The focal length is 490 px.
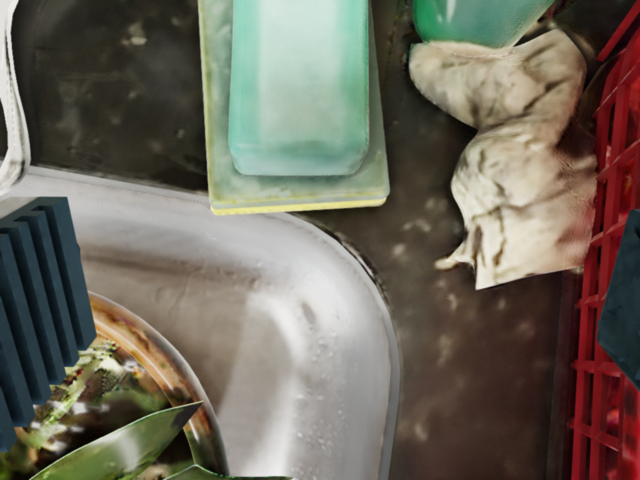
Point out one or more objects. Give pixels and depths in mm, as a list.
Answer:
- green soap bar (280,91): 190 mm
- beige crumpled cloth (552,185): 211 mm

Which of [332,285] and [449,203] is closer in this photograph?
[449,203]

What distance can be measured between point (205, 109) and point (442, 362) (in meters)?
0.160

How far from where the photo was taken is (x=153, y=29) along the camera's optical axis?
24.5 centimetres

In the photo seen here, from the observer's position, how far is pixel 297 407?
13.62 inches

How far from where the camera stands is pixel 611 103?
23.1 cm

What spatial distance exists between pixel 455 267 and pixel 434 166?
5.2 cm

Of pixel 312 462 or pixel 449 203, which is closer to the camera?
pixel 449 203

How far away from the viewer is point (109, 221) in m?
0.322

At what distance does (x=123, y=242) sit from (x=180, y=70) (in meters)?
0.145

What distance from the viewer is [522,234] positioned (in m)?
0.213

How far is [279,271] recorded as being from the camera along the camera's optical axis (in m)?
0.345

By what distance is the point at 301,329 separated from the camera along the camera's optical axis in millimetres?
352

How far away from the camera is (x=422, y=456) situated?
0.226 metres

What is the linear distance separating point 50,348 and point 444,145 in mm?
219

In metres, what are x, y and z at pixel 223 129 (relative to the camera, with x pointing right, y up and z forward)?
(-0.043, 0.049, 0.219)

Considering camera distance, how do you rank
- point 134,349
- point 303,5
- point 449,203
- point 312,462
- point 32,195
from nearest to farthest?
1. point 303,5
2. point 134,349
3. point 449,203
4. point 32,195
5. point 312,462

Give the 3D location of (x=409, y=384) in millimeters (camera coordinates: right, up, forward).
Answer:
(42, -68, 230)
